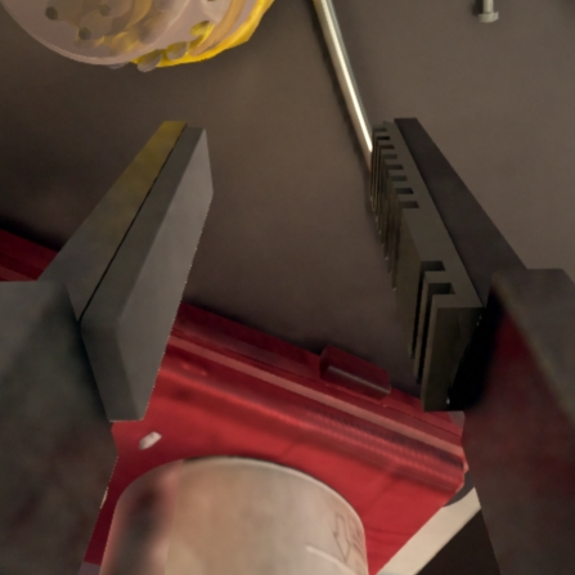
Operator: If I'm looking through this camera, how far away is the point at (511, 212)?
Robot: Its depth is about 19.8 cm.
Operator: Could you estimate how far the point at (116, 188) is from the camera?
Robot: It's 7.1 cm away.
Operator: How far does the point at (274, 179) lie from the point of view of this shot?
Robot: Maybe 19.6 cm.
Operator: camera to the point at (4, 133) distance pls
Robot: I'd say 19.2 cm.
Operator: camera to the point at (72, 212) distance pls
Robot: It's roughly 20.6 cm from the lens.
